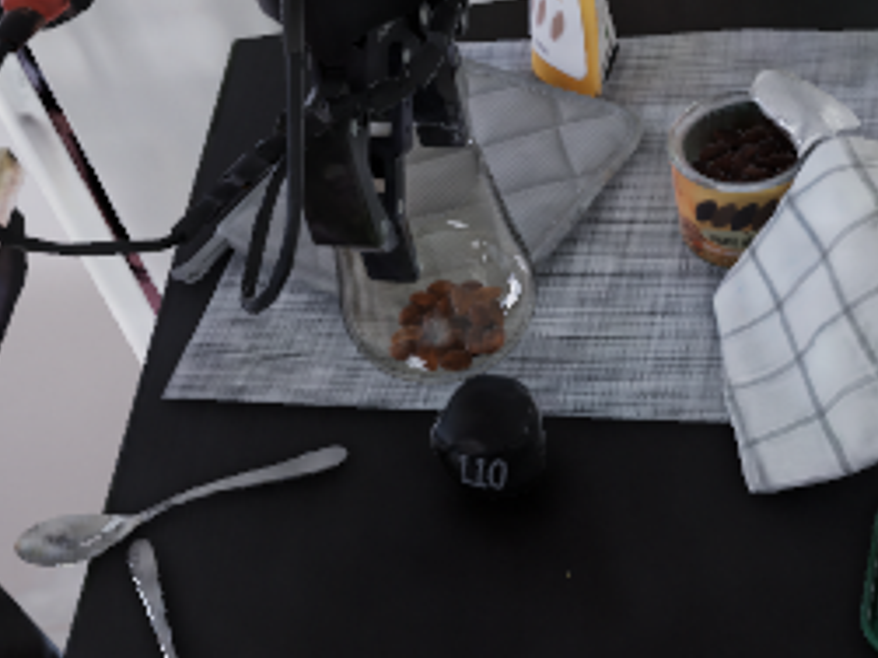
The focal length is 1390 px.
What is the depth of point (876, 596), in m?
0.62
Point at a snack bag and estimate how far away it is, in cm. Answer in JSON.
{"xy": [575, 26], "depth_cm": 87.7}
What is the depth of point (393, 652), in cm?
64.8
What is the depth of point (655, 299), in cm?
77.3
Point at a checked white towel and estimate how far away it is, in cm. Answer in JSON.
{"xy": [813, 323], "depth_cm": 68.6}
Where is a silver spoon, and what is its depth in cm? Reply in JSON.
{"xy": [71, 533], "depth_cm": 72.5}
